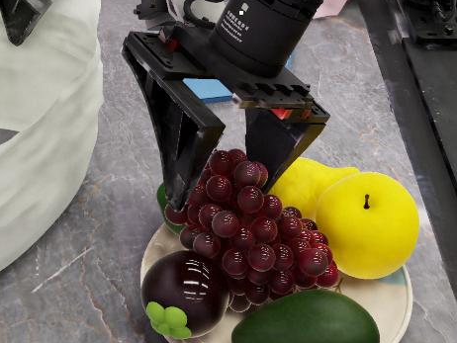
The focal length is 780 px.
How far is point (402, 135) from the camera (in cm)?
79.1
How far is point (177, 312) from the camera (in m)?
0.533
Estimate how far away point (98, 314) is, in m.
0.606
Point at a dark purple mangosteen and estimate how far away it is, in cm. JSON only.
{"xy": [183, 301], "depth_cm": 53.3}
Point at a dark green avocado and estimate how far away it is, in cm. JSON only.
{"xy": [317, 326], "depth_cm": 51.0}
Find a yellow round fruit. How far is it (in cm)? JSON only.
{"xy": [386, 222], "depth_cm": 57.0}
